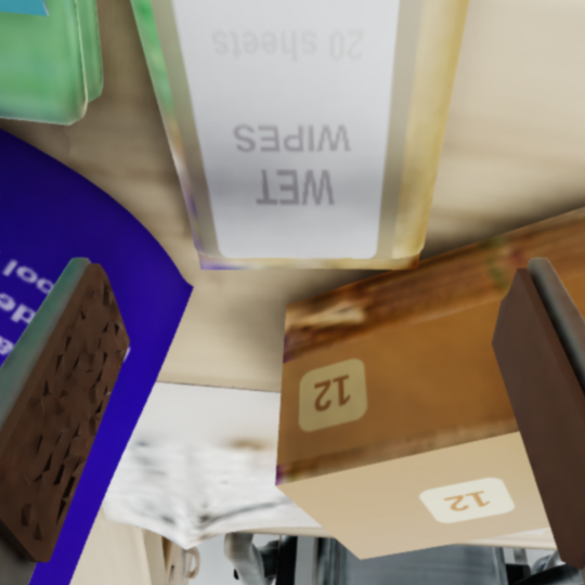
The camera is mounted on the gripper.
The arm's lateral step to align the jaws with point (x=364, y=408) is 16 millimeters right.
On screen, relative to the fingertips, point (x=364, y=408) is lower.
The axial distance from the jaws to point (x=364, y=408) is 16 millimeters.
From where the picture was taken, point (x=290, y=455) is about 167 millimeters away.
